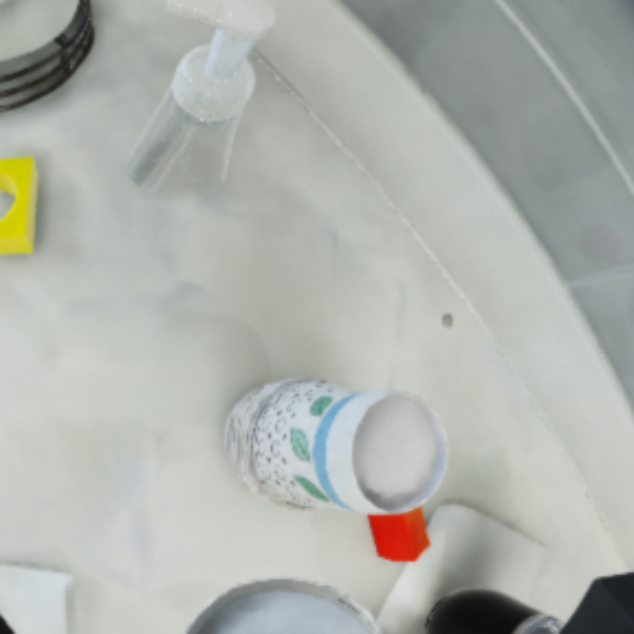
Question: Compared with the yellow block at 20,214, is the black tumbler at 461,617 closer to the camera? (yes/no)
Answer: No.

Question: I'd like the distance from the camera to the surface at 571,115.
Answer: 29.9 cm.

Question: How far apart, point to point, are the yellow block at 20,214 and the clear plastic bottle at 194,166?
Answer: 12.1 cm.

Question: Range to the clear plastic bottle at 194,166?
Answer: 33.6 cm.

Question: Assess if the surface at 271,249 is at a larger distance from the camera than the surface at 628,64. (yes/no)
Answer: Yes.

